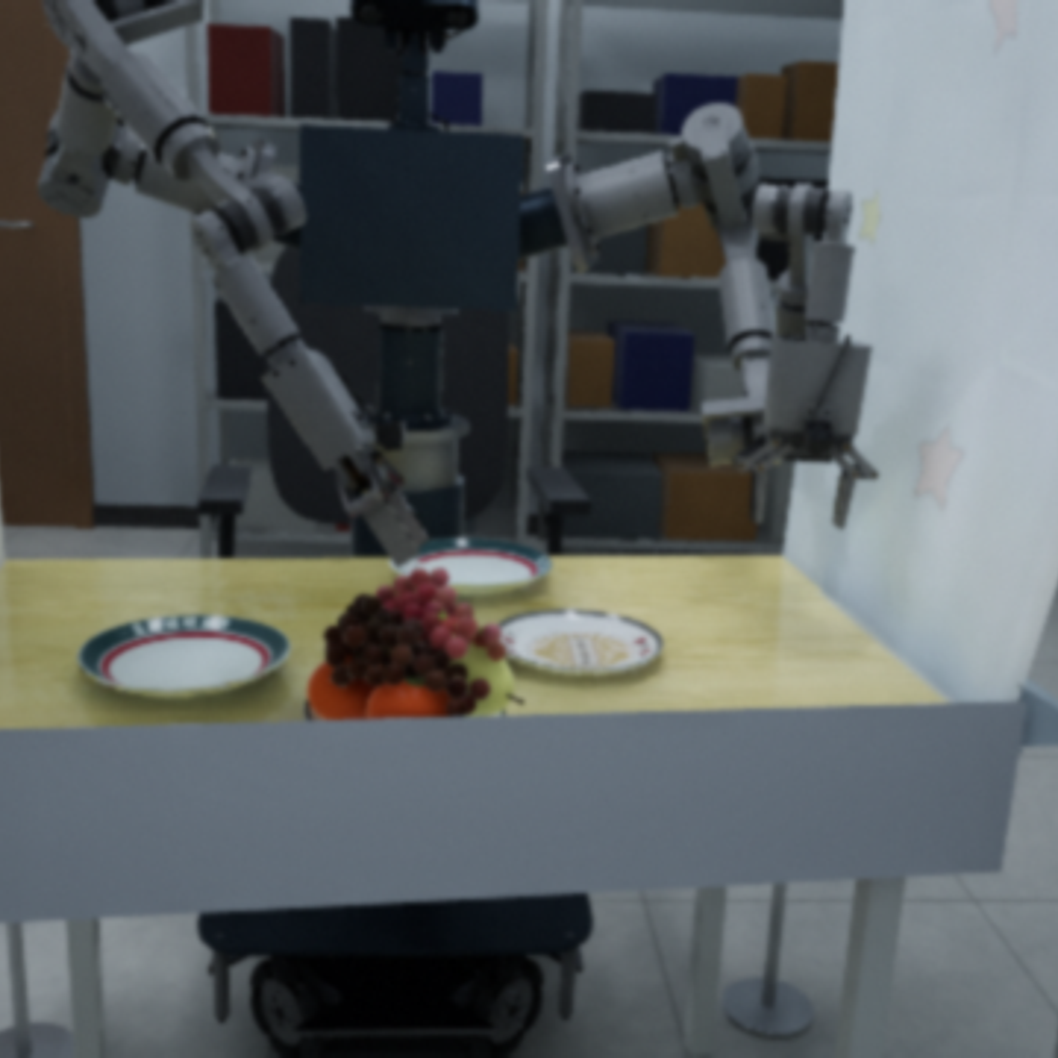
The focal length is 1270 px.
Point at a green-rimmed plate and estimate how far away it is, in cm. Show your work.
Pixel: (239, 648)
Edges: (77, 655), (288, 655)
Span in the image = 288 - 77 = 211 px
Actual span ≈ 19.6 cm
Depth = focal length * actual span / span in the image = 1270 * 19.6 / 211 = 118.0 cm
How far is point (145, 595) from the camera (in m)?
1.45
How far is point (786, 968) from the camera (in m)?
2.06
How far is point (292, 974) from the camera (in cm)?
173.5
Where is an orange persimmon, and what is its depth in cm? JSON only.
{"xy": [407, 695], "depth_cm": 104.5}
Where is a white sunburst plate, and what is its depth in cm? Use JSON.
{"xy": [586, 642], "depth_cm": 134.6}
